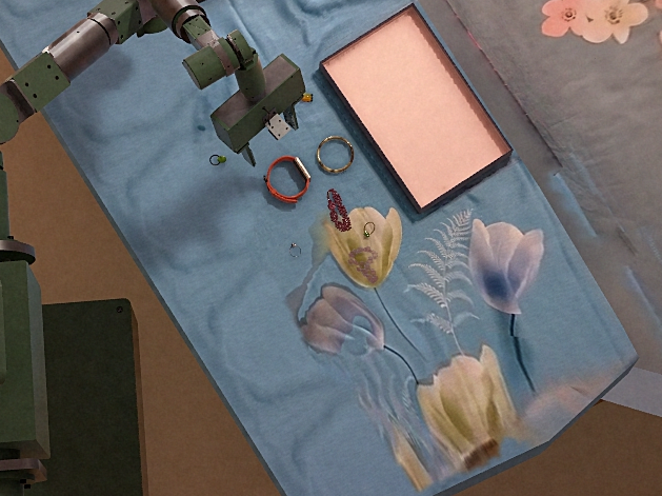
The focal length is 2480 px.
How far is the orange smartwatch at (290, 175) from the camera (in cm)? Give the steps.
True size ≈ 7.3 cm
Opposite edges: (271, 195), (302, 164)
Apparent size = √((302 − 271)² + (195 − 164)²) = 44 px
Distance = focal length × true size / apparent size = 2480 × 7.3 / 44 = 411.5 cm
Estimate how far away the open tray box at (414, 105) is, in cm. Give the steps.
True size ≈ 30.9 cm
Opposite edges: (365, 33), (467, 183)
Apparent size = √((467 − 365)² + (183 − 33)²) = 181 px
Distance = focal length × true size / apparent size = 2480 × 30.9 / 181 = 423.4 cm
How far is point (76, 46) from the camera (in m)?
3.882
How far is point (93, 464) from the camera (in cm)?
452.3
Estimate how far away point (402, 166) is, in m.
4.138
